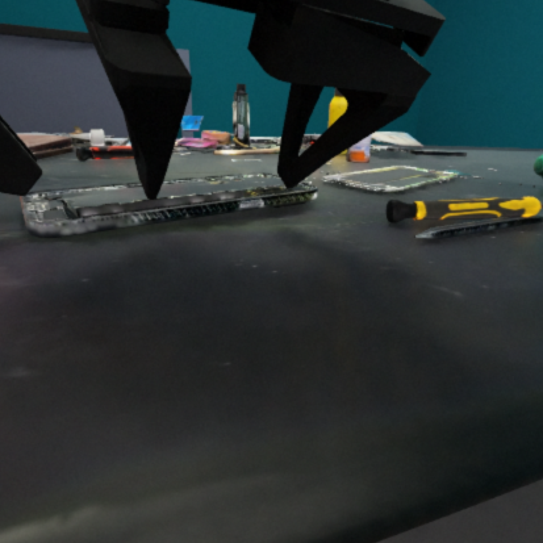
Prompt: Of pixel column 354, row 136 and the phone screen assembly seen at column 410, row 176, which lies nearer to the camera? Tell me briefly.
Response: It's pixel column 354, row 136.

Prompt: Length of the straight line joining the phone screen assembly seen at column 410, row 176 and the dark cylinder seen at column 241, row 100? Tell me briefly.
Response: approx 33.7 cm

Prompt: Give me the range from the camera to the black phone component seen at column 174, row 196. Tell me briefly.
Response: Its depth is about 19.8 cm.

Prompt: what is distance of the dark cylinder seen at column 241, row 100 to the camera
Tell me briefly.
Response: 59.3 cm from the camera.

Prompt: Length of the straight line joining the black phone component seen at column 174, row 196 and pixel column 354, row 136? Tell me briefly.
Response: Roughly 9.5 cm.

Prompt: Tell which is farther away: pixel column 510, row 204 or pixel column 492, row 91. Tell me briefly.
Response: The more distant is pixel column 492, row 91.

